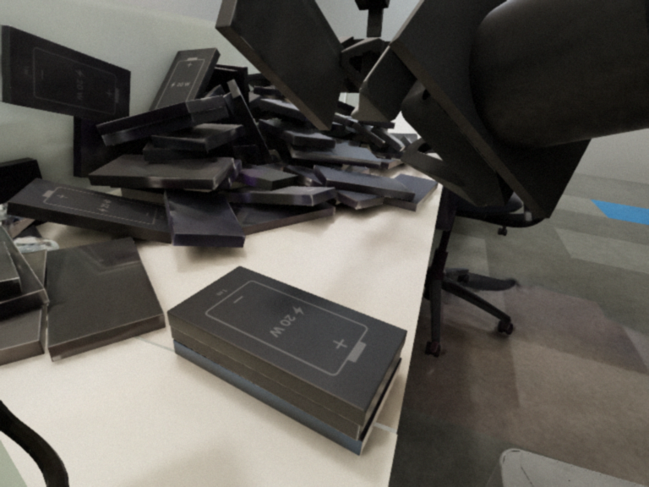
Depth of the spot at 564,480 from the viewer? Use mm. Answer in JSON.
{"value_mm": 710}
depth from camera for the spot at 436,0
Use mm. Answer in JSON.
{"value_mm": 124}
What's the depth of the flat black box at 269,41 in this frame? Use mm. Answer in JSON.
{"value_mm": 313}
